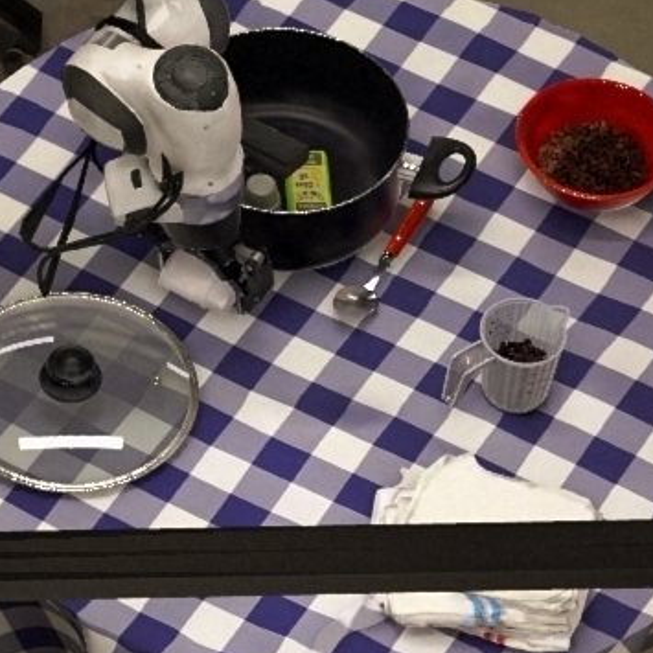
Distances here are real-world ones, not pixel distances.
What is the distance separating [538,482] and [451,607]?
0.656ft

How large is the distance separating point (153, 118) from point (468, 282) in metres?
0.460

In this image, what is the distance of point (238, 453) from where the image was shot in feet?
14.377

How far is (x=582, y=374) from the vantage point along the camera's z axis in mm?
4471

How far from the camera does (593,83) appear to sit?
4644 mm

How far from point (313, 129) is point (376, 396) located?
0.344m

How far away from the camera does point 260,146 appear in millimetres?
4367

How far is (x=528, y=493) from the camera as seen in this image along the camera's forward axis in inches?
170.14

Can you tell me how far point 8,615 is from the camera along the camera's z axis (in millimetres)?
4385

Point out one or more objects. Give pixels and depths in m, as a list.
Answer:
- red bowl (607, 92): 4.648 m
- clear measuring cup (549, 332): 4.425 m
- glass lid (76, 392): 4.370 m
- brown chunks (624, 168): 4.632 m

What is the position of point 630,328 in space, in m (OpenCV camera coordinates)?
(0.296, 0.002, 4.512)

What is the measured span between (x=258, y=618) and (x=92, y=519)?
0.190 meters

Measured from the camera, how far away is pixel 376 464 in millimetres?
4384

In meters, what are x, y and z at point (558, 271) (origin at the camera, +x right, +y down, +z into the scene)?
(0.228, -0.054, 4.553)

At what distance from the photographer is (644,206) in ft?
15.140
